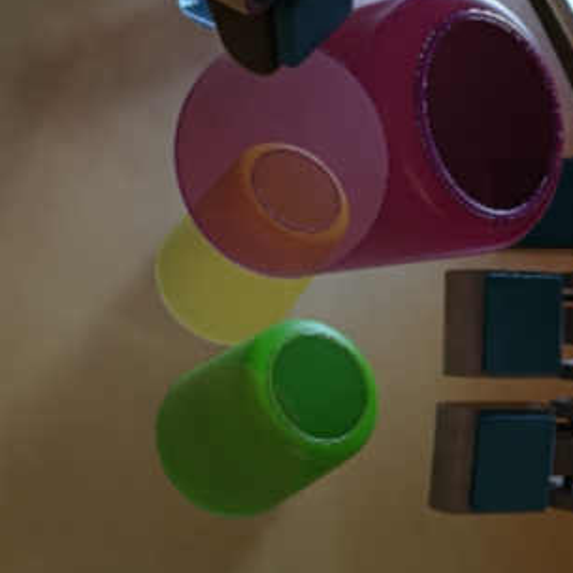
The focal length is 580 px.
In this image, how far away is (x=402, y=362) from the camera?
1.119 feet

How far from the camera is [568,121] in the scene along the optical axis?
634mm

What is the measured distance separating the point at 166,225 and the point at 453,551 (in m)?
0.243

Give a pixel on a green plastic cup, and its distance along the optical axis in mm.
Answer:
[274,415], 193 mm

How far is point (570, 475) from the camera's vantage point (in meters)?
0.121

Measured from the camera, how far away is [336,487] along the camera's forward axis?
0.285m

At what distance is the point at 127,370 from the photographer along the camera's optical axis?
0.264m

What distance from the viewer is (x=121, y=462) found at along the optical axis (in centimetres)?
24.3

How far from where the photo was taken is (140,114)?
0.335 m

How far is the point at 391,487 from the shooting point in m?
0.299

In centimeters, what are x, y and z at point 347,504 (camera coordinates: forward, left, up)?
(28.3, -3.1, -11.2)

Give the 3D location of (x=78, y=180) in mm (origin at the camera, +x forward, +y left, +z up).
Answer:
(296, 112, 58)

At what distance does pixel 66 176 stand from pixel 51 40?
109 mm
